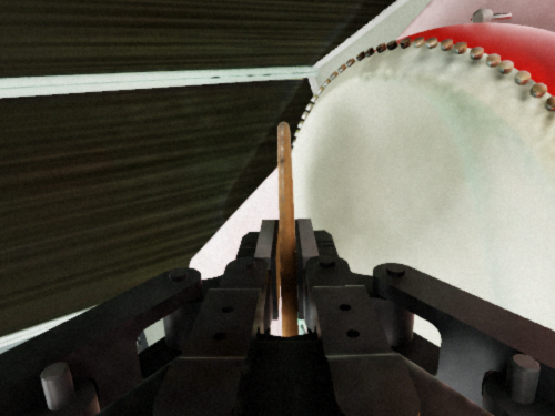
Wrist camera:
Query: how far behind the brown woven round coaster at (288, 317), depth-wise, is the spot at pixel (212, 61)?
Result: approximately 1066 mm
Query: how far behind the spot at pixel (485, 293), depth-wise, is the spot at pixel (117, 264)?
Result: approximately 891 mm
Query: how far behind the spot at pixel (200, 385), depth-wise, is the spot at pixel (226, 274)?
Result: approximately 49 mm
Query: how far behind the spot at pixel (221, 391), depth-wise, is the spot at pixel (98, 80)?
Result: approximately 1033 mm
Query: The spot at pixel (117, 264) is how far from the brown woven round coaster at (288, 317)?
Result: approximately 1041 mm
